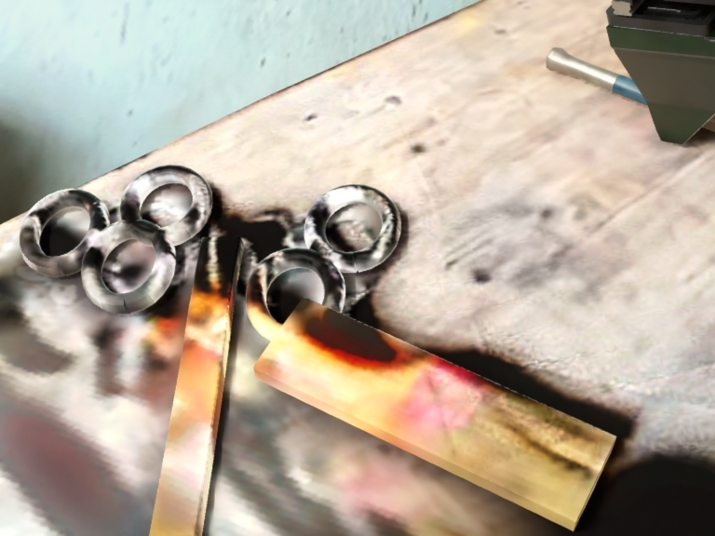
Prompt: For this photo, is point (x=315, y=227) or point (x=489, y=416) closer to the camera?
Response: point (x=489, y=416)

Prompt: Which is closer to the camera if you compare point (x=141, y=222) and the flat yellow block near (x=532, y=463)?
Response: the flat yellow block near (x=532, y=463)

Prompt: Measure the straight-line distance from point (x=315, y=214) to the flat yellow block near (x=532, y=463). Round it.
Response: 16 cm

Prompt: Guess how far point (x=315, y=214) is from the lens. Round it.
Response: 52 cm

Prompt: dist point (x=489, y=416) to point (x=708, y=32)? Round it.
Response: 18 cm

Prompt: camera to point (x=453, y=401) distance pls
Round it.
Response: 44 cm

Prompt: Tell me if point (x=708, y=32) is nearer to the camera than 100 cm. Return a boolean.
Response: true

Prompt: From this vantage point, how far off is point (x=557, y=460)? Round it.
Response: 42 cm

